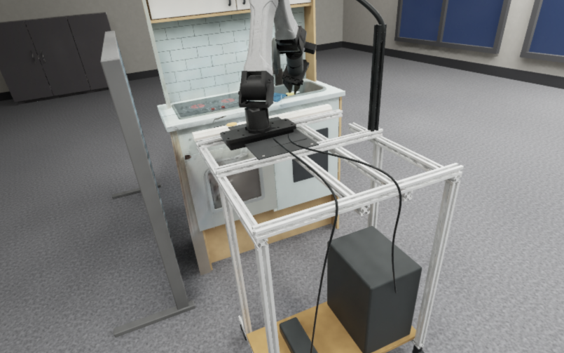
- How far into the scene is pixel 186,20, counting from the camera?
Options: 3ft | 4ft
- 4ft
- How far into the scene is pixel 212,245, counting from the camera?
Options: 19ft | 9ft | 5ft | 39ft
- 5ft
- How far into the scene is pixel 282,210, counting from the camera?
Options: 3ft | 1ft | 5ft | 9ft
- 5ft
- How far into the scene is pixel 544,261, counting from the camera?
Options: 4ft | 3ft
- 4ft
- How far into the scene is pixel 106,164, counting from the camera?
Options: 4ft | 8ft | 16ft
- 8ft
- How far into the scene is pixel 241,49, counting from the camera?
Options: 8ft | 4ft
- 4ft
